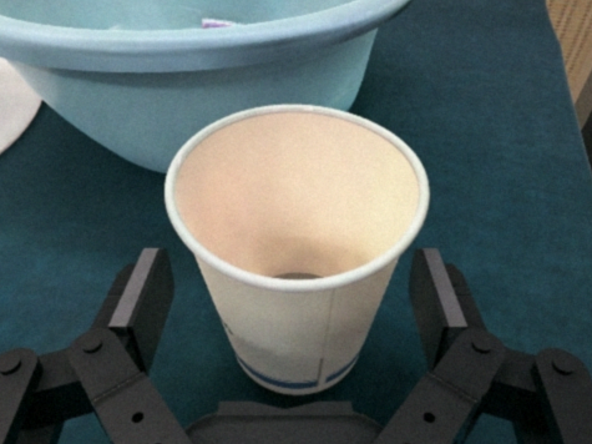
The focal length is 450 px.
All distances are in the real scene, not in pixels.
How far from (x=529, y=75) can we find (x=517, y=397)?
0.296 metres

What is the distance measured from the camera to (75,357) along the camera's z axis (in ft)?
0.379

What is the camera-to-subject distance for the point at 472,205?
0.242 m

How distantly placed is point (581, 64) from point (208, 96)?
5.064 ft

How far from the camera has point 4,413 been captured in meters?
0.103

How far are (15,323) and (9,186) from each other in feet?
0.314

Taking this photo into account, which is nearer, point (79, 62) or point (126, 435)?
point (126, 435)

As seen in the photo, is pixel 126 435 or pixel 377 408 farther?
pixel 377 408

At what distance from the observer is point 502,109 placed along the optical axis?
0.307 meters

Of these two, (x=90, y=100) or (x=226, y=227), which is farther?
(x=90, y=100)

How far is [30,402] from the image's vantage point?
0.360 feet

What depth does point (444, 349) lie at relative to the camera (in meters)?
0.128

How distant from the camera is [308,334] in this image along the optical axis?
128 mm

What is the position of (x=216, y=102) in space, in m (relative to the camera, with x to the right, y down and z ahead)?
(-0.035, -0.053, 0.203)

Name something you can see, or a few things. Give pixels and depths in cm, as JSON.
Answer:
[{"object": "white paper cup", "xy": [324, 233], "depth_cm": 18.6}]

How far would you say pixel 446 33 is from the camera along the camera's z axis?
15.29 inches

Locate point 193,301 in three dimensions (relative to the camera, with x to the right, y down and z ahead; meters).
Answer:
(-0.045, 0.035, 0.201)

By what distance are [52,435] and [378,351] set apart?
0.382ft
